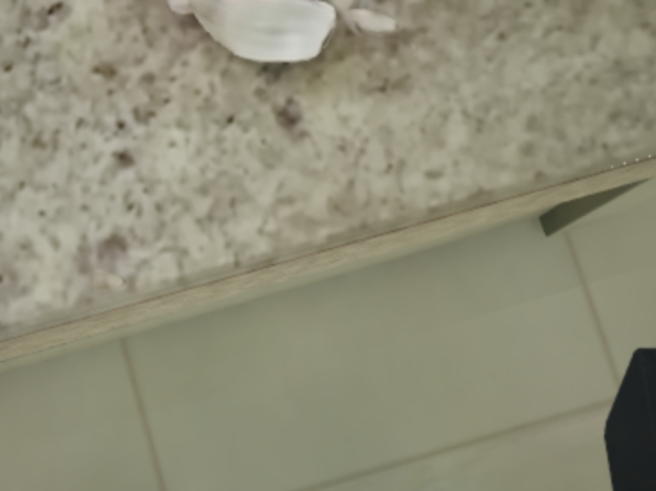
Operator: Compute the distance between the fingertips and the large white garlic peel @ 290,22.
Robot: 0.164 m
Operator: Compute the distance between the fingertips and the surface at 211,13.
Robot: 0.167 m
